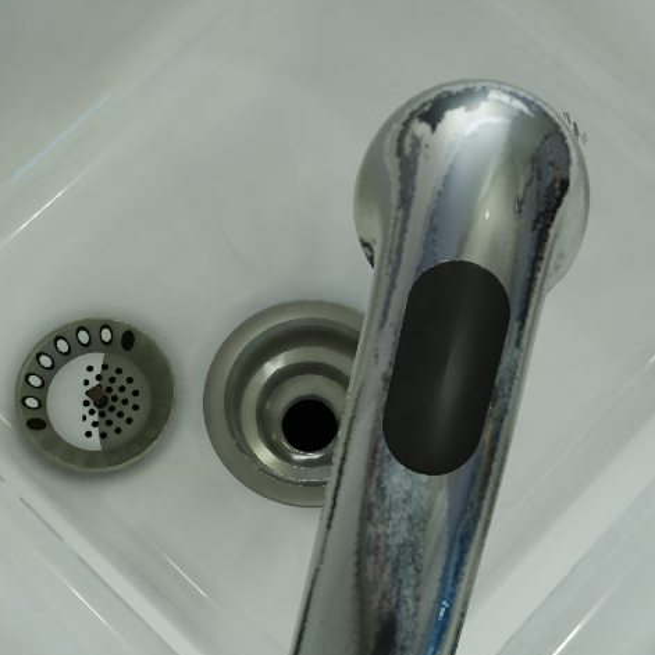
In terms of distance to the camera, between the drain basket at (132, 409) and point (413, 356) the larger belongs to the drain basket at (132, 409).
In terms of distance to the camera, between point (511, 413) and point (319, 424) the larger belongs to point (319, 424).
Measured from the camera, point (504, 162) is 24.1 cm away.
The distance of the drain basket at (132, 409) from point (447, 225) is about 43.3 cm.
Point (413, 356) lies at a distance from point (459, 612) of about 5.0 cm.
